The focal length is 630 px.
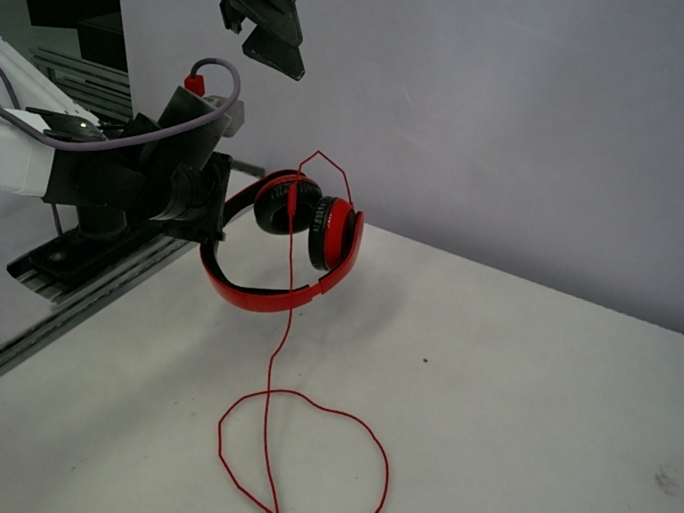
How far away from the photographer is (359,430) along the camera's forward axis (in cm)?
65.6

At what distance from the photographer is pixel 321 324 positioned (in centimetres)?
79.1

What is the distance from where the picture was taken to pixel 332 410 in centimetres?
67.2

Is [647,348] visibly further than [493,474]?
Yes

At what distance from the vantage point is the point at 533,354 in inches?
30.57

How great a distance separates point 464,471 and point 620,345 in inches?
12.31

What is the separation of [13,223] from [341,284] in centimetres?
49.3

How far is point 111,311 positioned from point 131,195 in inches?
11.33

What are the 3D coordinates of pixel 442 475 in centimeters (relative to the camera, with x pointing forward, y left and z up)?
(61.8, -9.9, -21.6)

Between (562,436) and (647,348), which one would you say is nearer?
(562,436)

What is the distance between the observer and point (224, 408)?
66.7 cm

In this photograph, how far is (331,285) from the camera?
0.723 m

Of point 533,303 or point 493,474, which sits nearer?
point 493,474

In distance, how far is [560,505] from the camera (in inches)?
23.64

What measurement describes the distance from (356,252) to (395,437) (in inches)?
8.55

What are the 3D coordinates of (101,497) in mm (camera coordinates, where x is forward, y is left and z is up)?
(570, 219, -219)

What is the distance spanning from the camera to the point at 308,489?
593mm
